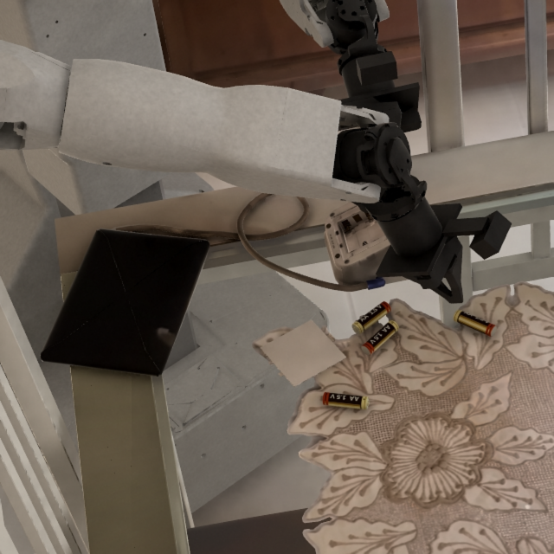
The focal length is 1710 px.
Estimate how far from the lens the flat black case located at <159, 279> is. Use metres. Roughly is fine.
2.0 metres
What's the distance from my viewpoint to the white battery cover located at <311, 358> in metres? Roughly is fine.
1.9 metres
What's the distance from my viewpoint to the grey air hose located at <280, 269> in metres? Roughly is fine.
2.0 metres
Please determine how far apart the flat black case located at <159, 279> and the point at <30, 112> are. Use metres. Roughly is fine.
0.4 metres
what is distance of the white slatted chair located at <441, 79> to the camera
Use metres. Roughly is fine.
2.1 metres
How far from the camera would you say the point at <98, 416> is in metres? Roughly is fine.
1.9 metres
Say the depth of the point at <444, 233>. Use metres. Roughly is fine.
1.8 metres
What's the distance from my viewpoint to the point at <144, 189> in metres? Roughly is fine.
2.4 metres
